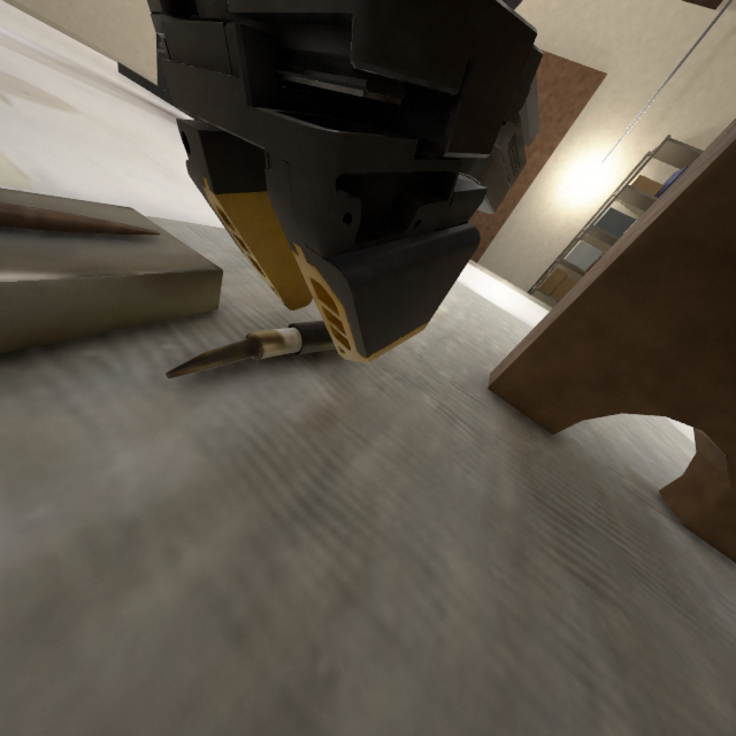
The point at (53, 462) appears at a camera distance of 6.0 cm.
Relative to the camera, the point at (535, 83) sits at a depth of 8.4 cm.
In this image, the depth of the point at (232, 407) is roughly 9.3 cm.
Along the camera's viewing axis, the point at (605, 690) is 7.6 cm out.
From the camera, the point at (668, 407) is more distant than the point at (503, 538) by 5.8 cm.
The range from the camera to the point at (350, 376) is 14.0 cm.
